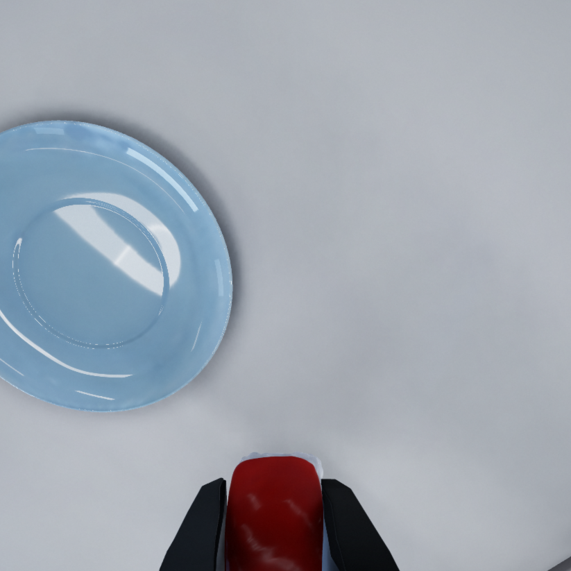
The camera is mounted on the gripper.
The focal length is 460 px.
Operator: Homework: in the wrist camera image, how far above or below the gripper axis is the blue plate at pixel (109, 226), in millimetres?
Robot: up: 82 millimetres
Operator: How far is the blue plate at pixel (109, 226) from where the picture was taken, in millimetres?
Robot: 145 millimetres
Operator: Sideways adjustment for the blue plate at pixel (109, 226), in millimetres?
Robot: left: 53 millimetres
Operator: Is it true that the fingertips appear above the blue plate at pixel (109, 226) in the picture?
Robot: no
